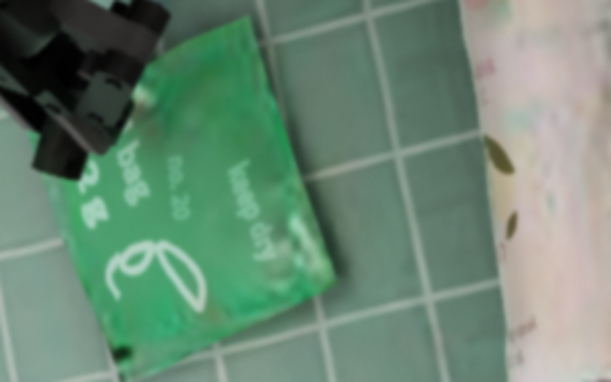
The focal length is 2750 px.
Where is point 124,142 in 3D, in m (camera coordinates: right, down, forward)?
(-0.060, -0.016, 0.916)

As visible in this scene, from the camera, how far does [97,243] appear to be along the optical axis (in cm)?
92.1

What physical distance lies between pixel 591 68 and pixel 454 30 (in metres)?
0.092

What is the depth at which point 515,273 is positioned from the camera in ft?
2.637

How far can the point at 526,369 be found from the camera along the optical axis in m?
0.799

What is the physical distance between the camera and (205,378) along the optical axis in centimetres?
91.0

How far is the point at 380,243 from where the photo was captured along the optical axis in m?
0.885

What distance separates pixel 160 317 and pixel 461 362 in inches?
4.15

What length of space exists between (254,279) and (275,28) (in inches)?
3.26

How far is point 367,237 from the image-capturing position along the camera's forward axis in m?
0.887

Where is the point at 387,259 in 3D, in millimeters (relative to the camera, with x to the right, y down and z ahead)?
(26, 22, 884)

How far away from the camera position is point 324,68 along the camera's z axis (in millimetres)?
896

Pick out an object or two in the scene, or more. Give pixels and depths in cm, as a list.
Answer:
- green packet (221, 264): 89.9 cm

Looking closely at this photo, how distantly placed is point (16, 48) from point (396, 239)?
0.158 m

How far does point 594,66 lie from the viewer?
2.602 feet
